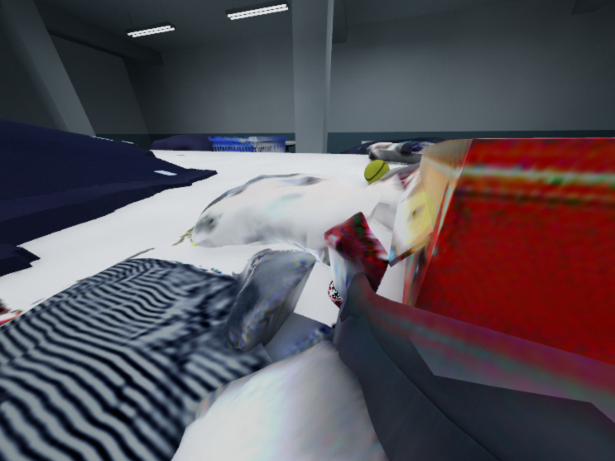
Operator: 0.1 m: is the spot at (160, 276) farther than that from the camera? Answer yes or no.
Robot: Yes.
Operator: 0.1 m: is the spot at (478, 184) farther than that from the camera? Answer yes or no.
Robot: No.
Operator: 0.12 m: is the navy jacket located at (17, 224) farther than that from the camera? Answer yes or no.
Robot: Yes.
Operator: 0.2 m: is the spot at (454, 308) farther than that from the camera? Answer yes or no.
Robot: No.
